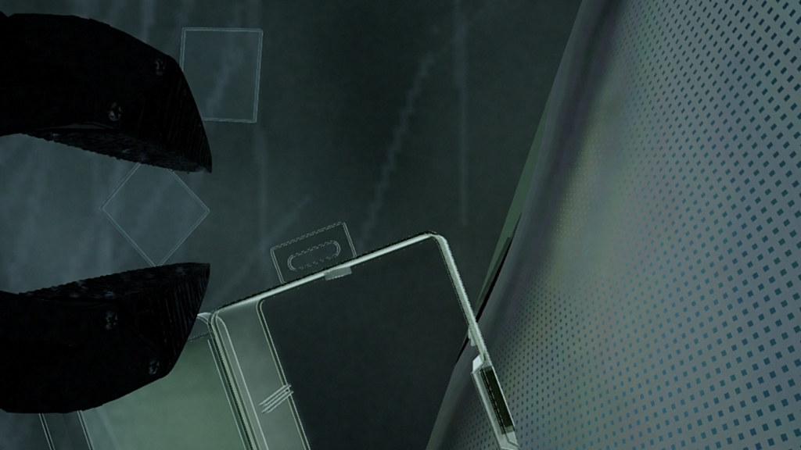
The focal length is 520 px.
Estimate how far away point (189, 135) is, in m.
0.164
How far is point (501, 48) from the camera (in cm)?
26.6
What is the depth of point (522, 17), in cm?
26.4
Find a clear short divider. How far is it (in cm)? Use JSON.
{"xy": [231, 53], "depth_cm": 29.0}
